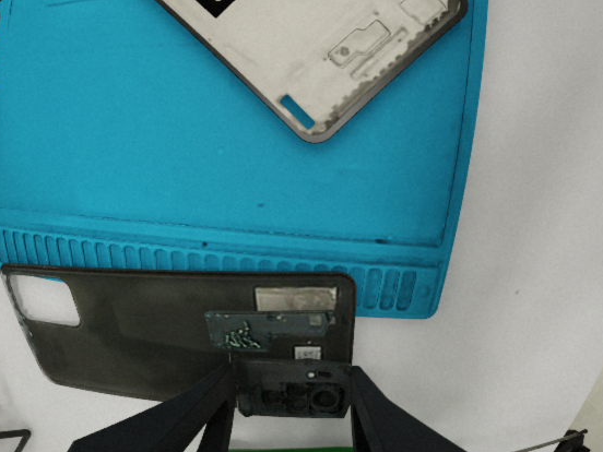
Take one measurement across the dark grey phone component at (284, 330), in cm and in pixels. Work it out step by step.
Actual span ≈ 4.4 cm
Opposite edges: (208, 331), (326, 330)
Apparent span = √((326 - 208)² + (331 - 330)²) = 118 px
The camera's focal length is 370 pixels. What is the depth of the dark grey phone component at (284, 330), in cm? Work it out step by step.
Distance from the camera = focal length · actual span / apparent span = 370 · 4.4 / 118 = 13.8 cm
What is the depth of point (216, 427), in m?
0.113
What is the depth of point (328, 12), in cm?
9.9
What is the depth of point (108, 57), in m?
0.102
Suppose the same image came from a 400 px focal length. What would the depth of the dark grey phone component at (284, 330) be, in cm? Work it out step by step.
Distance from the camera = focal length · actual span / apparent span = 400 · 4.4 / 118 = 14.9 cm
